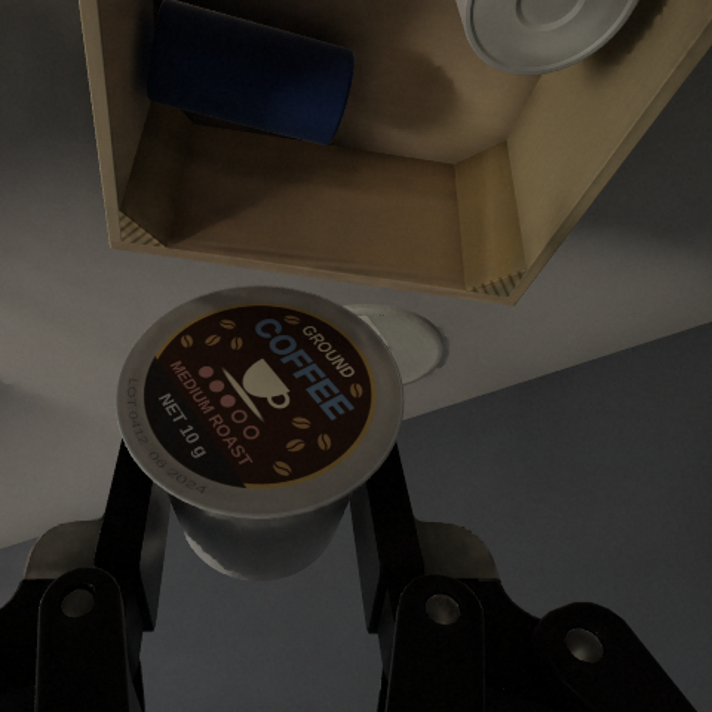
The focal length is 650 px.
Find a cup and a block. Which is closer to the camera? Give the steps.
Cup: at (257, 473), depth ≈ 10.2 cm
Block: at (313, 76), depth ≈ 18.4 cm
Compare the depths: 10.2 < 18.4
Answer: cup
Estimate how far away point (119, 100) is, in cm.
16.8
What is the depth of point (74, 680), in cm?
8.4
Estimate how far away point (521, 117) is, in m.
0.215
